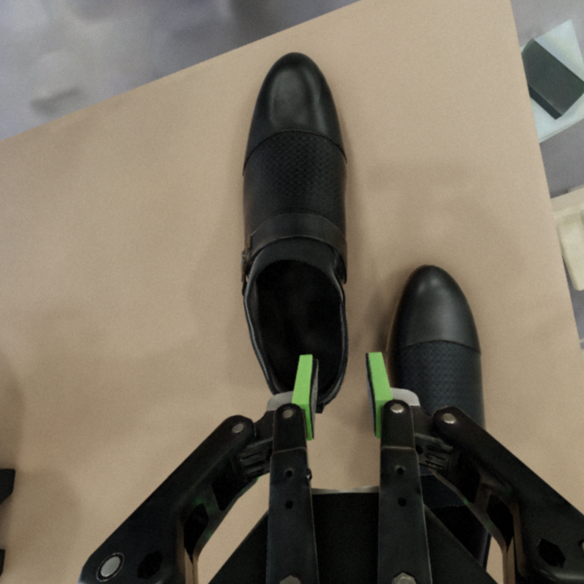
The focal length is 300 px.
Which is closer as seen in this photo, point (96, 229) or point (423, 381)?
point (423, 381)

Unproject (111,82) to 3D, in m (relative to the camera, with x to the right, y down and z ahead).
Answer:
(-0.627, -0.755, 1.210)

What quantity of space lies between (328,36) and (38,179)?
0.29m

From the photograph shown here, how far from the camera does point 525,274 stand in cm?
24.6

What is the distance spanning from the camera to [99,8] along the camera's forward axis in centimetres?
118.4

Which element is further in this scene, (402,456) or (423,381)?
(423,381)

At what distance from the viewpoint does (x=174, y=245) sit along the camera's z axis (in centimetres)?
30.3

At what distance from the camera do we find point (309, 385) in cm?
13.4

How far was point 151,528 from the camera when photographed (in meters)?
0.09

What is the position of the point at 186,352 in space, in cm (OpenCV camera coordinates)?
(-10.0, 6.1, 31.5)

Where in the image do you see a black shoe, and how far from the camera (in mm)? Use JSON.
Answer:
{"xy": [277, 300], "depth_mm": 259}

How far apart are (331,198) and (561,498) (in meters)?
0.19

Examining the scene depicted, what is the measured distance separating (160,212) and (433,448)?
293mm

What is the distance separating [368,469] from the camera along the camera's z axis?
298mm

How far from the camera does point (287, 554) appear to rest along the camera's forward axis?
0.230 ft

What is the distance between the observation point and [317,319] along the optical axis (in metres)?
0.25

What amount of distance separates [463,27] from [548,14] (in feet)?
4.04
